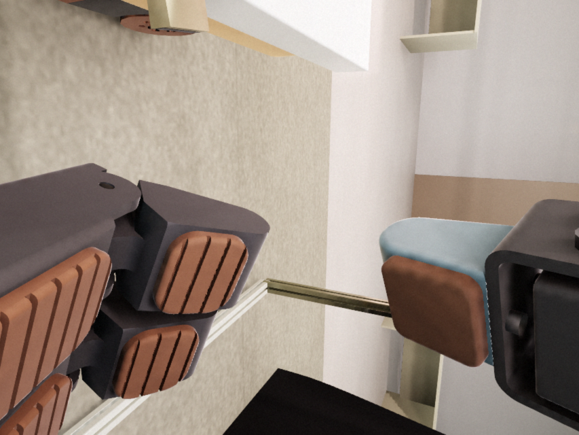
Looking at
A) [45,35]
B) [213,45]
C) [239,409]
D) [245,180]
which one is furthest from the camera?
[239,409]

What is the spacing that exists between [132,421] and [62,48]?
2.664 feet

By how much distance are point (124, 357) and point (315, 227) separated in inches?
71.45

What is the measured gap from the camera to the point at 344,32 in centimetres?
16.2

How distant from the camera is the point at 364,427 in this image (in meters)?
1.289

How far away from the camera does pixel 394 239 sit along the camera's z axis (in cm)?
7.3

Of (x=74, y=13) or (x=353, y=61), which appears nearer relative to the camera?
(x=353, y=61)

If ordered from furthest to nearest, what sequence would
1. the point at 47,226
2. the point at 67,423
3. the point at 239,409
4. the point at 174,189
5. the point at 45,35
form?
the point at 239,409
the point at 67,423
the point at 45,35
the point at 174,189
the point at 47,226

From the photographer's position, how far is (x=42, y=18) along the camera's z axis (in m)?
0.641

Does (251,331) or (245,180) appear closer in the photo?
(245,180)

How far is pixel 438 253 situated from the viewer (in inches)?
2.55

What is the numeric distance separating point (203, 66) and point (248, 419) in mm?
1150

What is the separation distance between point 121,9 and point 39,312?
0.738 meters

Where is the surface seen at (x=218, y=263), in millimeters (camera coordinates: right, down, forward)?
(-13, 9, 71)

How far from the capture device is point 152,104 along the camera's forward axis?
34.15 inches

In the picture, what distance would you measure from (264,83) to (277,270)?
2.342 feet

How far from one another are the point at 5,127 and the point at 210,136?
513 millimetres

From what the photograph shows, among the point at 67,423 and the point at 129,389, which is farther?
the point at 67,423

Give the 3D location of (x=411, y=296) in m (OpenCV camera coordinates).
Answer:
(0.022, 0.014, 0.068)

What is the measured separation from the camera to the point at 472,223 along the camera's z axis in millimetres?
70

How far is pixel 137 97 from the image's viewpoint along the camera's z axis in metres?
0.829

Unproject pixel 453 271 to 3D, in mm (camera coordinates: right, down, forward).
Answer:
(27, 9, 61)

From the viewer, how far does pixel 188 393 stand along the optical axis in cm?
109.4
